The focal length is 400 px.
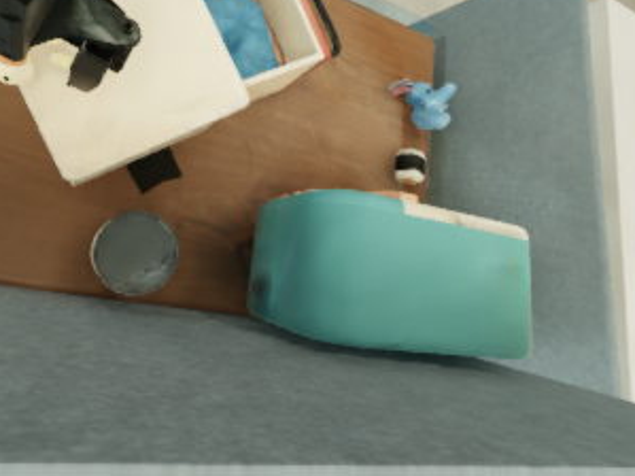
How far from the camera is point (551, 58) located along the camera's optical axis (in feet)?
1.654

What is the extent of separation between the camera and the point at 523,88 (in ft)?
1.706

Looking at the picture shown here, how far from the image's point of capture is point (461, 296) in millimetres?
340

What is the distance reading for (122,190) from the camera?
330mm

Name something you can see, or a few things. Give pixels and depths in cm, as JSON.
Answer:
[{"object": "tin can", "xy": [145, 239], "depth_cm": 29.6}, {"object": "teal toy microwave", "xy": [385, 264], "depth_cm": 30.3}, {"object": "blue elephant", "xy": [423, 107], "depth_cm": 50.5}]

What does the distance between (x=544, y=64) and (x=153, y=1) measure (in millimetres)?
452

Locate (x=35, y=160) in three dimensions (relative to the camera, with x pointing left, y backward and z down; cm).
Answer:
(24.1, -28.7, -6.6)

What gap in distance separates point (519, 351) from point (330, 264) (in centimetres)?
17.3

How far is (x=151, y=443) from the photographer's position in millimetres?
98

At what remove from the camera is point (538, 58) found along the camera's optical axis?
51.2 cm

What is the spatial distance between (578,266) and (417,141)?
205 millimetres

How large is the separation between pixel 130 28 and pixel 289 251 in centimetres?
20.4

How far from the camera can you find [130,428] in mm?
103

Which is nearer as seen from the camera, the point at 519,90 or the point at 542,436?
the point at 542,436

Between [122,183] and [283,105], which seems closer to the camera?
[122,183]

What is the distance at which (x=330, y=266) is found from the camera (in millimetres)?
292

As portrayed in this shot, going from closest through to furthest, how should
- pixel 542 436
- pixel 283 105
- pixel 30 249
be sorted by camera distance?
pixel 542 436
pixel 30 249
pixel 283 105

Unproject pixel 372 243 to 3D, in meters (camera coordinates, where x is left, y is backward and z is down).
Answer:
(-0.030, -0.298, -0.002)
